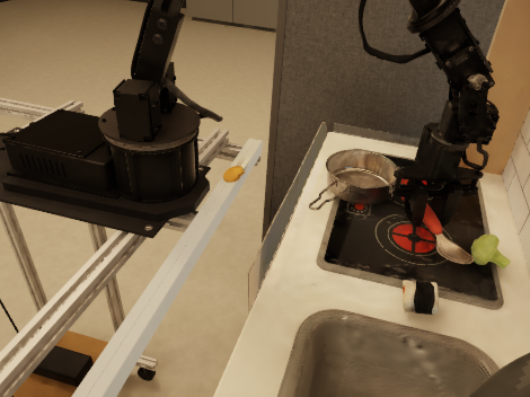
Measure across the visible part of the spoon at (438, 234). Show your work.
True size: about 6.7 cm
Edges: (424, 217), (463, 263)
Apparent size = sqrt((463 - 424)^2 + (263 - 217)^2) = 60 px
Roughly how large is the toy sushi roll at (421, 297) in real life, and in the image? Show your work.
True size: about 3.2 cm
Edges: (402, 297), (438, 297)
Apparent size = 438 - 402 = 36 px
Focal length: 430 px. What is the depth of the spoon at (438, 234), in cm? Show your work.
Depth = focal length * true size / apparent size = 430 * 6.7 / 60 = 48.0 cm
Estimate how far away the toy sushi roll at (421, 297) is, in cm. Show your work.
Depth = focal length * true size / apparent size = 430 * 3.2 / 36 = 38.2 cm
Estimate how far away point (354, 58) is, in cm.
80.3
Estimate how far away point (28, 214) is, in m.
1.534
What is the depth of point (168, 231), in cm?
151.6
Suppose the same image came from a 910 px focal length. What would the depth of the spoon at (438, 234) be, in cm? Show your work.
Depth = focal length * true size / apparent size = 910 * 6.7 / 60 = 101.6 cm
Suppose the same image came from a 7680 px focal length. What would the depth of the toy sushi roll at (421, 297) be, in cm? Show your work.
Depth = focal length * true size / apparent size = 7680 * 3.2 / 36 = 682.7 cm
